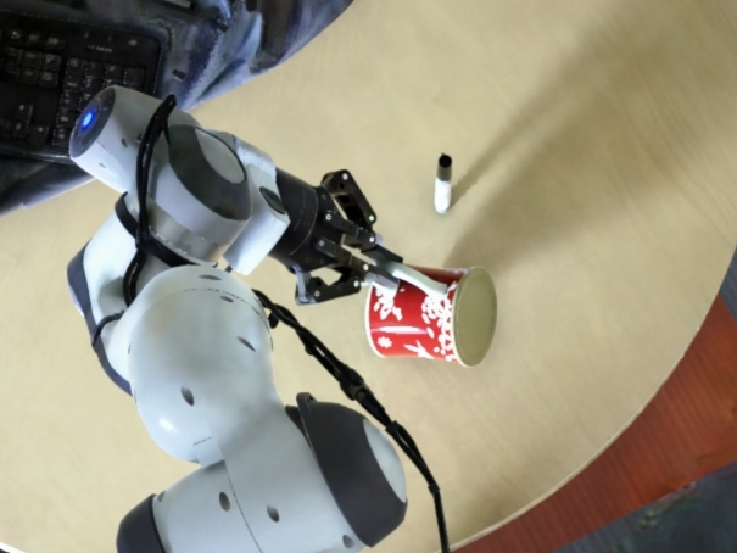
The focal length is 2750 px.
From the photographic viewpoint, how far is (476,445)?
8.581ft

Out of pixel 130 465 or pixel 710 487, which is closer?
pixel 130 465

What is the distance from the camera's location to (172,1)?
2737 mm

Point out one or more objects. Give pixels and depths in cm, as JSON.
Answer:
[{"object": "red mug", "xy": [451, 311], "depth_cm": 252.7}]

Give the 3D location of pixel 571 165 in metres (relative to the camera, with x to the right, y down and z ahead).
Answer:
(0.200, -0.109, 2.696)

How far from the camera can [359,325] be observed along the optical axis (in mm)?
2649

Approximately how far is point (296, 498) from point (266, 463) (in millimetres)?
36

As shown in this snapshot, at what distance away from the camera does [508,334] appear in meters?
2.647

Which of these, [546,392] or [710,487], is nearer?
[546,392]

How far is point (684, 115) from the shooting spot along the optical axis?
2711 millimetres

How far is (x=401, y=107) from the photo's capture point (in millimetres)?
2712

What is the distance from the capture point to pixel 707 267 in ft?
8.748

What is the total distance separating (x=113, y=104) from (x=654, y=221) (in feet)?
2.032

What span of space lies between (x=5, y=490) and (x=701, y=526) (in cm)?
104.9

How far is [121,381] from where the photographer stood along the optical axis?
2.147 m

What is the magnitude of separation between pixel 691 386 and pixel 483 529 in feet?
2.777

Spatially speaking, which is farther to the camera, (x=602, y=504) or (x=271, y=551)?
(x=602, y=504)

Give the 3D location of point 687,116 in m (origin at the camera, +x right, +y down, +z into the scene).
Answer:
(0.315, -0.158, 2.710)
